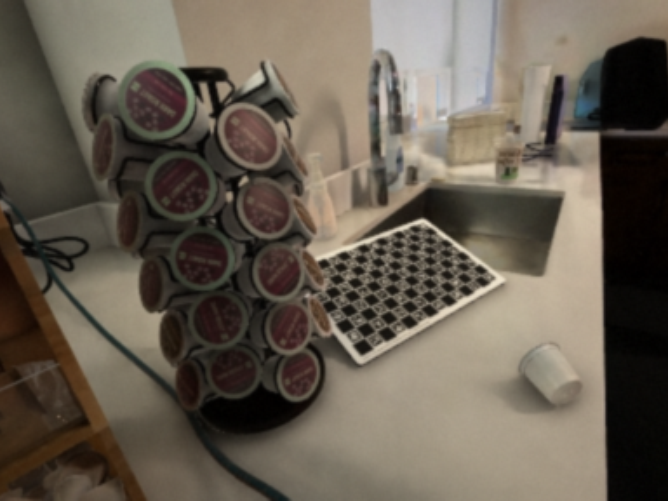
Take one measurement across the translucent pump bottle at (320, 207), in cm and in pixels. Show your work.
Actual size ≈ 18.5 cm
Opposite edges: (311, 154), (326, 239)
Size in the image = √((326 - 311)² + (239 - 154)²) = 86 px
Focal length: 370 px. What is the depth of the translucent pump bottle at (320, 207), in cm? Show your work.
Depth = focal length · actual size / size in the image = 370 · 18.5 / 86 = 79.6 cm
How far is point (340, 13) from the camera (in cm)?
89.5
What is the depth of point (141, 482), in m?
0.340
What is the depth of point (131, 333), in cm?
55.8
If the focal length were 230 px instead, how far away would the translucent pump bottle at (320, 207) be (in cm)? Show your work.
Depth = focal length · actual size / size in the image = 230 · 18.5 / 86 = 49.5 cm
